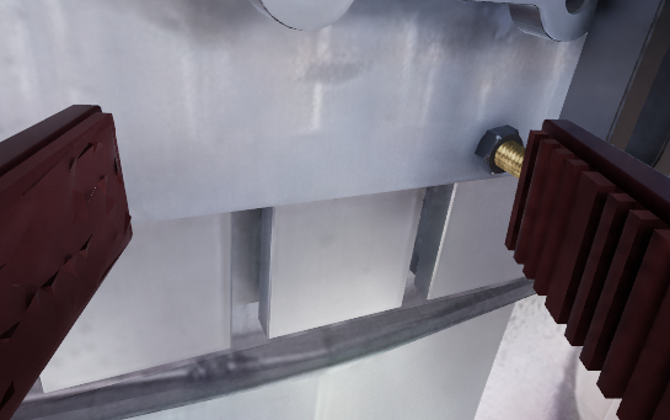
how far apart the point at <185, 293> and the point at <307, 91>
Use centimeters.
Answer: 10.9
quick check: the point at <185, 293> or the point at <561, 233> closer to cam?
Answer: point at <561, 233>
Can you tell how far the point at <57, 363> is from the camera? Use centimeters.
Answer: 20.6
Which is farther out, the point at <627, 32> or the point at <58, 366>?
Answer: point at <58, 366>
how far between the point at <561, 233> and the point at <58, 366>
Use centimeters.
Answer: 21.4
How far away does the point at <307, 91> sit from the point where this was shot? Use centimeters.
Answer: 16.3
What's the straight distance from the point at <57, 363> over to the point at <627, 32>? Use centimeters.
Answer: 23.9
